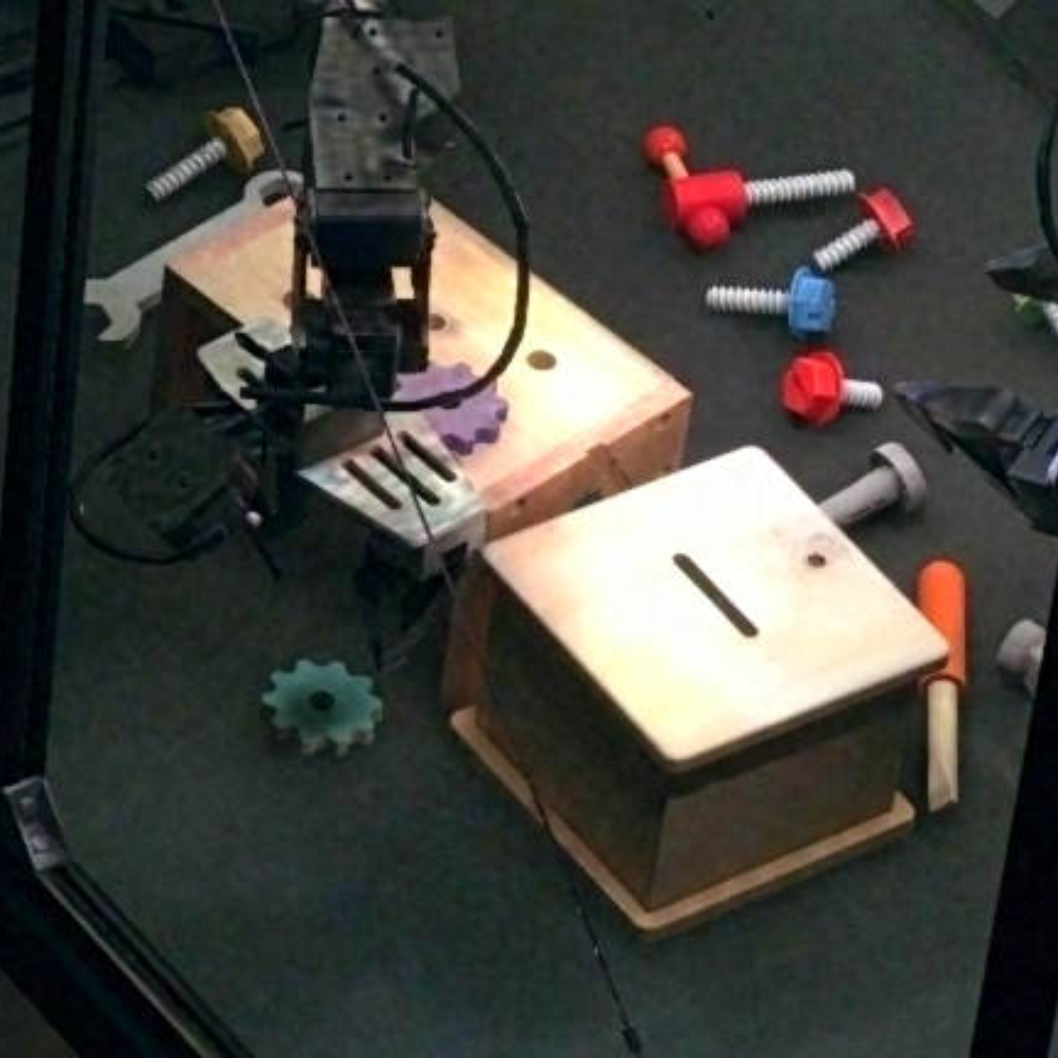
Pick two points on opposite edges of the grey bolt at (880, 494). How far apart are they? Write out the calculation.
True size ≈ 3.9 cm
Edge pixels: (854, 521), (915, 460)
Apparent size = √((915 - 854)² + (521 - 460)²) = 86 px
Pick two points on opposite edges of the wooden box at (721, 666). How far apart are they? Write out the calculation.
True size ≈ 18.6 cm
Edge pixels: (647, 482), (807, 879)
Apparent size = √((807 - 647)² + (879 - 482)²) = 428 px
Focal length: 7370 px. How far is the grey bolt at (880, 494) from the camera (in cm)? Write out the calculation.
Distance = focal length · true size / apparent size = 7370 · 3.9 / 86 = 334.2 cm
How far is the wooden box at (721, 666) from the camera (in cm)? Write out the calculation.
Distance = focal length · true size / apparent size = 7370 · 18.6 / 428 = 320.3 cm
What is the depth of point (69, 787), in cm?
320.6
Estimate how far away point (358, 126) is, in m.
3.07
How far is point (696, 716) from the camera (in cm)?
311.7
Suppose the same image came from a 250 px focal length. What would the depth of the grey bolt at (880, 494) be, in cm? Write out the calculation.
Distance = focal length · true size / apparent size = 250 · 3.9 / 86 = 11.3 cm
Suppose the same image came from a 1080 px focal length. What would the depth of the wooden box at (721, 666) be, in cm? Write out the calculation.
Distance = focal length · true size / apparent size = 1080 · 18.6 / 428 = 46.9 cm
